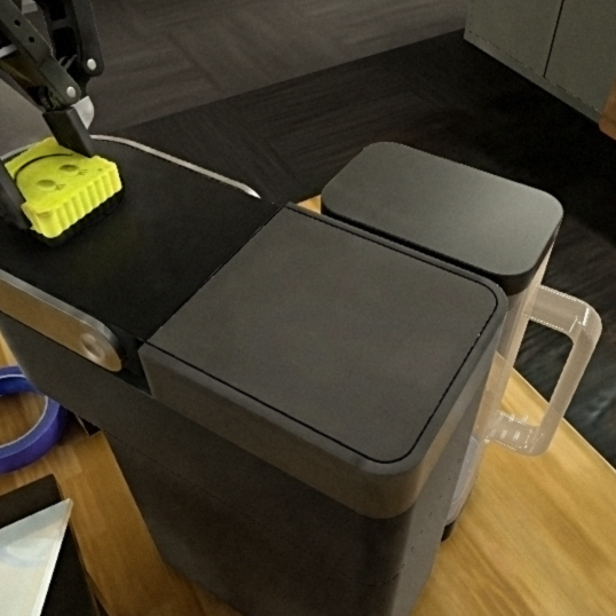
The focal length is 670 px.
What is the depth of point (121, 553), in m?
0.546
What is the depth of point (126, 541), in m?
0.553
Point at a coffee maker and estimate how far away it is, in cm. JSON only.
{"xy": [250, 474], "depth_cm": 31.5}
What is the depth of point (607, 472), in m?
0.595
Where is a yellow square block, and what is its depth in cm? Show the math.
Pixel: (85, 184)
Edges: (23, 210), (106, 159)
Size in pixels = sqrt((106 - 23)^2 + (210 - 159)^2) = 97 px
Real size: about 5.1 cm
Distance = focal length * real size / size in pixels = 670 * 5.1 / 97 = 35.2 cm
